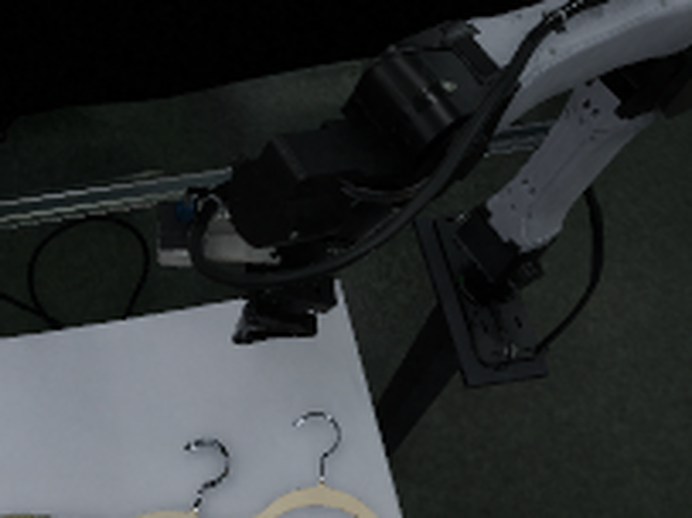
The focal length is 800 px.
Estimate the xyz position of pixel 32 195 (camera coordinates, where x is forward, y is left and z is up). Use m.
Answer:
(1.698, 0.702, 0.143)

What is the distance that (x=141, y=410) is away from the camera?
849mm

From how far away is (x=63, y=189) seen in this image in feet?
5.643

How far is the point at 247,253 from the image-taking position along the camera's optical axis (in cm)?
59.0

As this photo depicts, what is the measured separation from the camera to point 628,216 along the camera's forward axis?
193.5cm

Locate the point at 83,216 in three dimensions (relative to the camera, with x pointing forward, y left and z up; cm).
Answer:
(169.1, 58.1, 9.5)

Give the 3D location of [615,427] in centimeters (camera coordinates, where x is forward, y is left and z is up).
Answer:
(166.7, -51.1, -33.5)

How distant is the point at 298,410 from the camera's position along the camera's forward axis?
88.0 centimetres

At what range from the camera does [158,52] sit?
1753 millimetres

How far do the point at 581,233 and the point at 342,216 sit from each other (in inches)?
57.33

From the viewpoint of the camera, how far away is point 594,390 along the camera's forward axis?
5.580ft

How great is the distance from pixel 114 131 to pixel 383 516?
1277 mm

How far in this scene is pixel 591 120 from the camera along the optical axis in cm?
71.7

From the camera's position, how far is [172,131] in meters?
1.848

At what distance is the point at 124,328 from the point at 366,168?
48.7 cm
